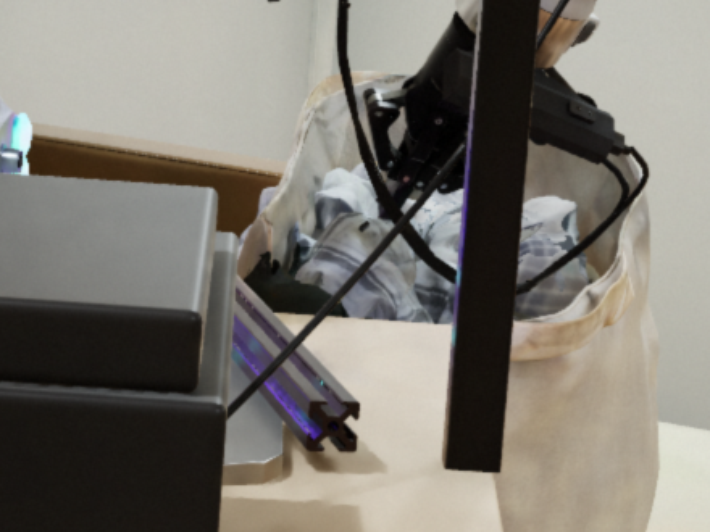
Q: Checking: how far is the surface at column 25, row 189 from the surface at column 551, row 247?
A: 110 cm
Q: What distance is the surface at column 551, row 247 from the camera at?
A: 225 cm
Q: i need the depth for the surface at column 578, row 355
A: 203 cm
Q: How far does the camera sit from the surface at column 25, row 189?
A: 119 cm
